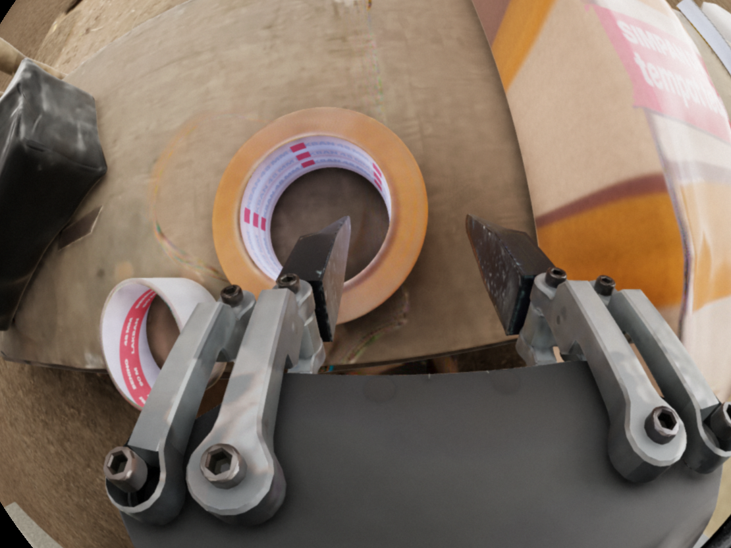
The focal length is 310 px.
### Give me the range from the camera to the dark flat parallelogram at 87,221. (Unit: cm) Leave out the unit.
20.1

### Give me the range from the camera to the surface at 186,18. (Unit: cm) Leave out the unit.
20.1

### Give me the range from the camera to the white tape roll at 125,324. (Unit: cm) Leave out the unit.
17.1

### Give me the range from the camera to the black wrapped parcel at 63,147. (Unit: cm) Leave out the unit.
15.2

### Give me the range from the camera to the surface at 707,154. (Unit: cm) Leave out the unit.
6.2

### Give me the range from the camera to the brown tape roll at 400,185. (Unit: cm) Leave out the unit.
13.8

